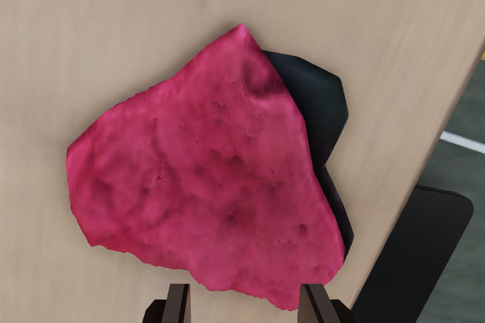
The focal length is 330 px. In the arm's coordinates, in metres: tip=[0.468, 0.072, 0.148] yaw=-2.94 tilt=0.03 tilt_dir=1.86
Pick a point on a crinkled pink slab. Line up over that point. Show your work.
Crinkled pink slab: at (171, 165)
Where the gripper would land: (234, 208)
Error right in the image ≈ -0.035 m
Error up in the image ≈ 0.028 m
Image right, in the arm's axes = (cos(yaw), sin(yaw)) = (cos(-2.94), sin(-2.94)) = (-0.980, -0.200)
Image up, in the arm's axes = (-sin(yaw), cos(yaw)) = (0.200, -0.980)
Move = error right × image right + error up × image up = -0.035 × (-0.980, -0.200) + 0.028 × (0.200, -0.980) = (0.040, -0.020) m
Goal = tip + move = (0.468, 0.072) + (0.040, -0.020) = (0.508, 0.052) m
Distance to move = √(0.040² + (-0.020)²) = 0.045 m
Already lined up (within 0.02 m)? 0.045 ≥ 0.02, so no
